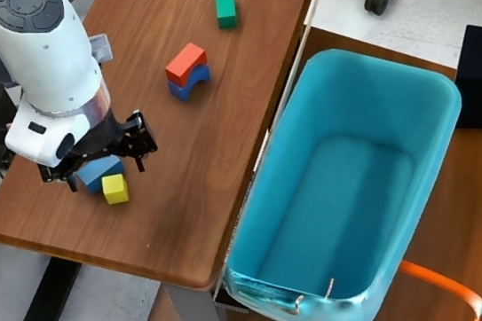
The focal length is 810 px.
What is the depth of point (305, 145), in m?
1.296
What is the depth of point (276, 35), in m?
1.283
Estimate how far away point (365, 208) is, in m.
1.283
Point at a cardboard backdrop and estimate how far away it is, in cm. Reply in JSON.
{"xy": [251, 185], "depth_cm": 97.0}
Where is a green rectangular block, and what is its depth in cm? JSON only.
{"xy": [226, 1], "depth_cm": 128.2}
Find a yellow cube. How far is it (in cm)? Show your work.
Location: (117, 189)
Edges: (112, 175), (117, 202)
Span in pixels = √((117 - 112)² + (202 - 175)²) = 27 px
Physical span ≈ 4.0 cm
Distance = focal length × physical span / span in pixels = 810 × 4.0 / 27 = 120.0 cm
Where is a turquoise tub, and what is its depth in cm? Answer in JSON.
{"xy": [352, 237], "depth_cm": 126.1}
